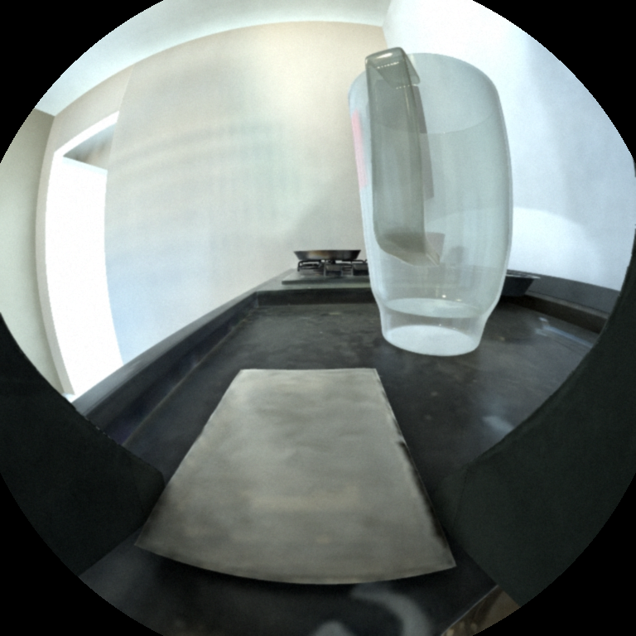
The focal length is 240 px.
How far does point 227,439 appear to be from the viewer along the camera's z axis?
7.6 centimetres

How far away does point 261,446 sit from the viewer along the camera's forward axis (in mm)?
73

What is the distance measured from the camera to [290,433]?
0.08 meters

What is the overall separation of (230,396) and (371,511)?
0.264ft

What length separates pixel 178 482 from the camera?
5.4 centimetres

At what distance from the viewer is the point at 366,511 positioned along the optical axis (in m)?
0.05

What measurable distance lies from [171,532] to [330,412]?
0.238 ft

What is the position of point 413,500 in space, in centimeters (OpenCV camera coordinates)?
(2.6, 5.0, 5.0)

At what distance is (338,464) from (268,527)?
0.096 feet

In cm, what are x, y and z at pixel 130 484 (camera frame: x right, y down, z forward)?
(-5.0, 4.5, 4.0)

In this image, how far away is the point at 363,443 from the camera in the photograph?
7.4 centimetres

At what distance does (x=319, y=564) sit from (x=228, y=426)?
61 millimetres

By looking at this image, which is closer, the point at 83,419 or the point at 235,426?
the point at 83,419

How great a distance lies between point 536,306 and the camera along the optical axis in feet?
1.03

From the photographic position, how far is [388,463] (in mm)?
64

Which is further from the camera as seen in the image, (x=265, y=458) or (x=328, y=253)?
(x=328, y=253)

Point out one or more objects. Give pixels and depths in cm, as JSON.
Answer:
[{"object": "flat rectangular sponge", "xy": [331, 502], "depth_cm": 5.2}, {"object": "clear jug", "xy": [447, 175], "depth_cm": 11.8}, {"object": "dark pan", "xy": [307, 253], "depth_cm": 62.1}]
